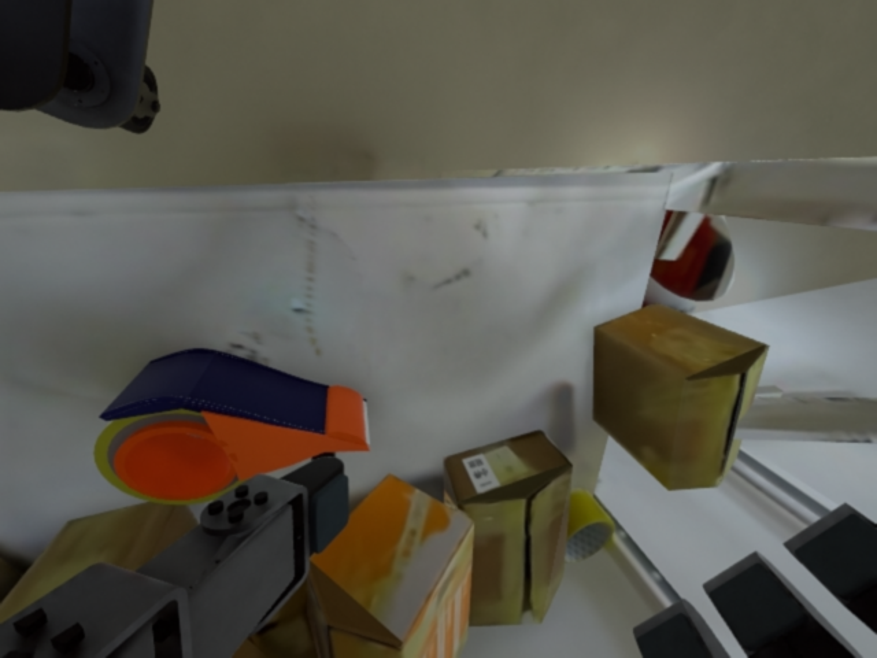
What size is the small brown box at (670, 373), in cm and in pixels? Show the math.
True span ≈ 16.4 cm
Edge pixels: (643, 467), (687, 315)
Apparent span = √((687 − 643)² + (467 − 315)²) = 158 px
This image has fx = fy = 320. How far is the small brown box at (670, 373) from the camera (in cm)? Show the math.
Depth = focal length × true span / apparent span = 320 × 16.4 / 158 = 33.2 cm
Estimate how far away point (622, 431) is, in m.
0.362
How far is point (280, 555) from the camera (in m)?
0.100
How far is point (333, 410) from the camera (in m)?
0.255
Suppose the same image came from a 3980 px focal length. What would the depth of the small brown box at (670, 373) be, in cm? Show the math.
Depth = focal length × true span / apparent span = 3980 × 16.4 / 158 = 413.1 cm
